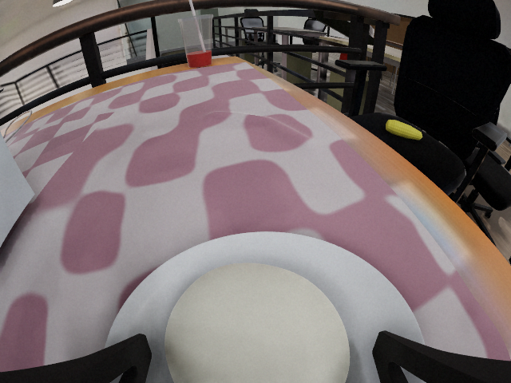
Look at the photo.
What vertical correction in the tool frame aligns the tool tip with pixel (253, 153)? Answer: up: 8.3 centimetres
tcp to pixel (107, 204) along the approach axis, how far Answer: 10.5 centimetres
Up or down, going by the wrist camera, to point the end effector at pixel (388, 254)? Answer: up
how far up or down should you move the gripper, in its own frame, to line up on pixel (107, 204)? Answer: up: 4.1 centimetres
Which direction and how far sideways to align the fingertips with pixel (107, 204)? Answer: left: 13.4 centimetres
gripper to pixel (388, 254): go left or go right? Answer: right
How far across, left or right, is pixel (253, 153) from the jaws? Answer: left: 0.5 centimetres
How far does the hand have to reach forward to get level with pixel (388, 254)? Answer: 6.1 centimetres
